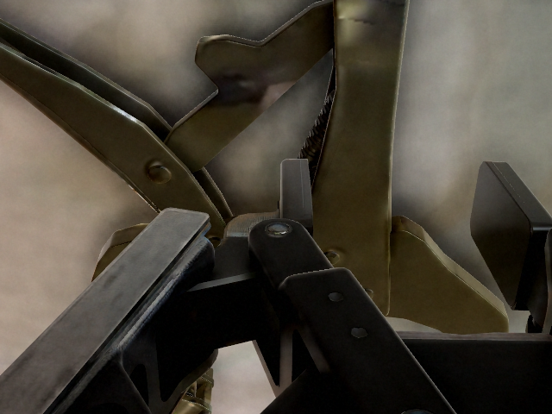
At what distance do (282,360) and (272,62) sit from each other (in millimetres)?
75

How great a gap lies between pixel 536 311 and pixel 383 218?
0.06 metres

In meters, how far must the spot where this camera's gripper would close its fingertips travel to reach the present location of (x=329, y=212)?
0.02

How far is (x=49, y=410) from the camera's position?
78 millimetres

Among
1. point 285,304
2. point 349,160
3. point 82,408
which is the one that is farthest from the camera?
point 349,160

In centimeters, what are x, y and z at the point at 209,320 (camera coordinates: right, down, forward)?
(-1.3, 2.2, 12.1)

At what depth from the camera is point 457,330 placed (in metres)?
0.22

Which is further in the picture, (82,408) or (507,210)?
(507,210)

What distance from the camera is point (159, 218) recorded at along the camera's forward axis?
4.70 inches

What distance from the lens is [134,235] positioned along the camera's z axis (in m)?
0.19

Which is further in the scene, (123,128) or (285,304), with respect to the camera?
(123,128)

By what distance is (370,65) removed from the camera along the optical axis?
14.9 centimetres

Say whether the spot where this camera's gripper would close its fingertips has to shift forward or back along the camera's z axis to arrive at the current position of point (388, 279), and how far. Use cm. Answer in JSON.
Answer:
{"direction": "forward", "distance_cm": 2.7}

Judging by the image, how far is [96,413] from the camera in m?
0.08

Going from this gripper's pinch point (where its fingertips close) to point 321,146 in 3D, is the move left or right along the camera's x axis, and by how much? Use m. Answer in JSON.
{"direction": "left", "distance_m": 0.018}

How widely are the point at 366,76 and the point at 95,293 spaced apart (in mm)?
85

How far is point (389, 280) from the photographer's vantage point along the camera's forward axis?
20.2 centimetres

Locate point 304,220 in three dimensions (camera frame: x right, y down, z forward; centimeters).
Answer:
(0.6, 0.3, 13.2)

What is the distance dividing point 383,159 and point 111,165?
0.236ft

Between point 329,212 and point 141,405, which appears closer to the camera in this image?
point 141,405

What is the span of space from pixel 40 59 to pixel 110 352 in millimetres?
95

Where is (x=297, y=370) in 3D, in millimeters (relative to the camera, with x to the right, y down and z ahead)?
(4, 27, 105)

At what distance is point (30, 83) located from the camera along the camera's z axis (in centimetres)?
15.3

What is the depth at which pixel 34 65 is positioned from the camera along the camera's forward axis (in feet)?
0.49

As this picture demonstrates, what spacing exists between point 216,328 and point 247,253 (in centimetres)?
1.6

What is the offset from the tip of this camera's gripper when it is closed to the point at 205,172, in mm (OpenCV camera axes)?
(-51, -5, 11)

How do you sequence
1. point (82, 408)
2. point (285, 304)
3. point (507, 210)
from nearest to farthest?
point (82, 408), point (285, 304), point (507, 210)
